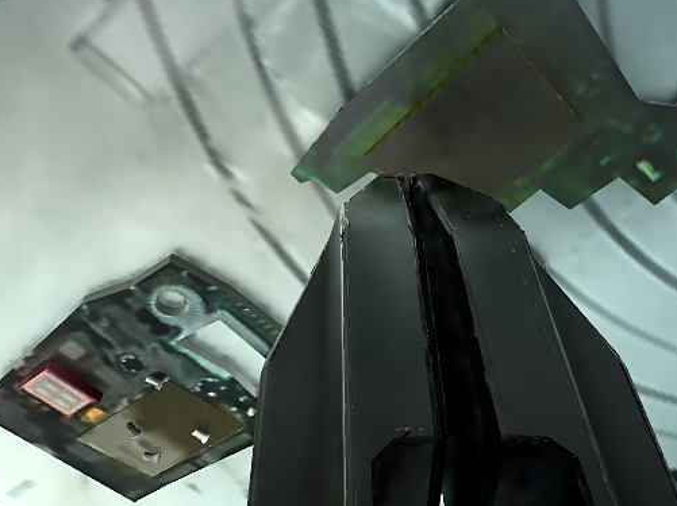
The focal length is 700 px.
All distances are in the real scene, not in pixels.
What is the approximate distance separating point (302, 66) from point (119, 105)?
0.098ft

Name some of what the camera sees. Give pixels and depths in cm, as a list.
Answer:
- green motherboard (543, 72): 10.4 cm
- dark rectangular plate (83, 425): 15.8 cm

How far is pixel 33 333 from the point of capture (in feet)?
0.47

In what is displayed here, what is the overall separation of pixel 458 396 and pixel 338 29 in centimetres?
6.0

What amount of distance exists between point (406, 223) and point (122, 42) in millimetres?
57

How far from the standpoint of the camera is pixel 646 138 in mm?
111

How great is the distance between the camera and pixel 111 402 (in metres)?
0.15

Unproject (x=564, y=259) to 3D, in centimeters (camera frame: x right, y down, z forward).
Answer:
(4.3, 0.1, 13.2)

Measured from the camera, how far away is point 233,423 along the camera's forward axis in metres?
0.16

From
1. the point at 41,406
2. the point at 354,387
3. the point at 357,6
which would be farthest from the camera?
the point at 41,406

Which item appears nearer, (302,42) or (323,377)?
(323,377)

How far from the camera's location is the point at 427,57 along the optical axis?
102mm

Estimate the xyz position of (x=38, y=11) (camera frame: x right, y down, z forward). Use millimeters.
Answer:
(-43, -35, 101)

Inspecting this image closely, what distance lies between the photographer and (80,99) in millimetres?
110

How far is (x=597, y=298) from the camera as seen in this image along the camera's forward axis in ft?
0.45

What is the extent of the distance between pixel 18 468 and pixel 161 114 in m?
0.11

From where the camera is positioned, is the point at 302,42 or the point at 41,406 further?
the point at 41,406

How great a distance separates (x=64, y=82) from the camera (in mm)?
108
